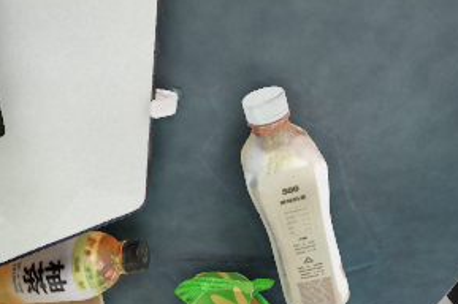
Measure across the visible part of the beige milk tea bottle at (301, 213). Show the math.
Physical size ≈ 5.2 cm
Opposite edges: (263, 223), (329, 206)
Size in the image = √((329 - 263)² + (223 - 206)²) = 68 px
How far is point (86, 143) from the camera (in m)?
0.19
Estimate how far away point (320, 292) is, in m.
0.26
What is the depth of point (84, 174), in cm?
19.9
